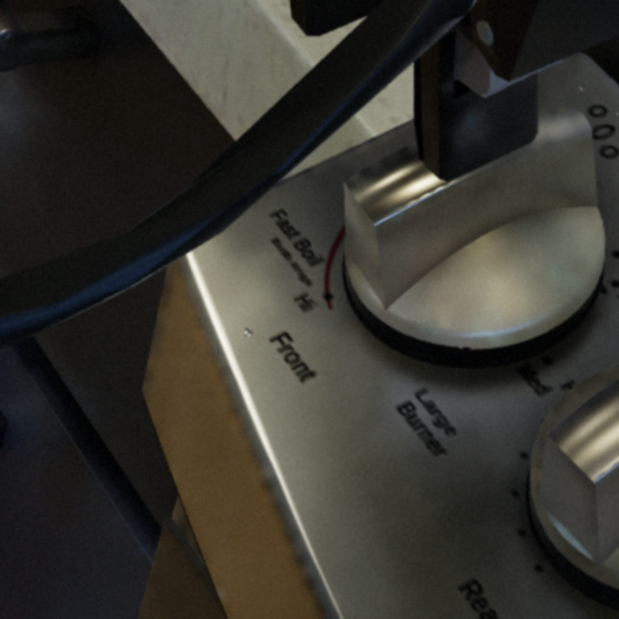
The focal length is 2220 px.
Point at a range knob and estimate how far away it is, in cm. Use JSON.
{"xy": [423, 241], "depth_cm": 43.2}
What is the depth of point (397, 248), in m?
0.430
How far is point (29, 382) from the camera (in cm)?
73.7
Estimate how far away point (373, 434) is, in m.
0.430
